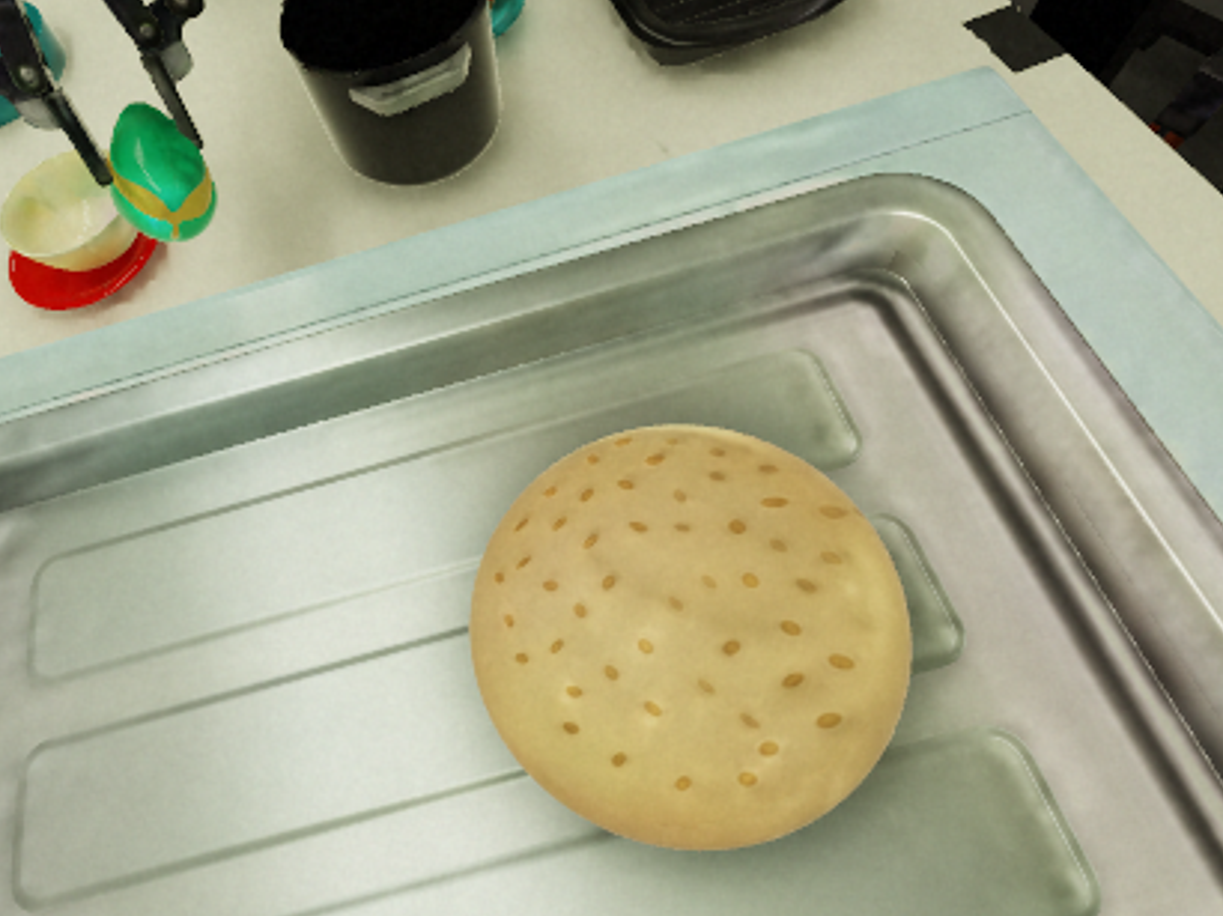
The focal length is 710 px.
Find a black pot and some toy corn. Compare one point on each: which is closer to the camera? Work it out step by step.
Black pot: at (401, 126), depth ≈ 38.3 cm
Toy corn: at (174, 186), depth ≈ 28.9 cm
Compare the depths: 28.9 < 38.3
Closer: toy corn
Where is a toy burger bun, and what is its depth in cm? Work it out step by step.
Position in the image: (705, 586)
Opposite edges: (534, 482), (846, 794)
Span in the image = √((846 − 534)² + (794 − 482)²) = 441 px
Actual span ≈ 6.0 cm
Distance from the camera = focal length × actual span / span in the image = 710 × 6.0 / 441 = 9.7 cm
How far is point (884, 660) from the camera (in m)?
0.094
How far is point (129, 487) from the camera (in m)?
0.144
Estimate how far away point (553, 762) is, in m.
0.097
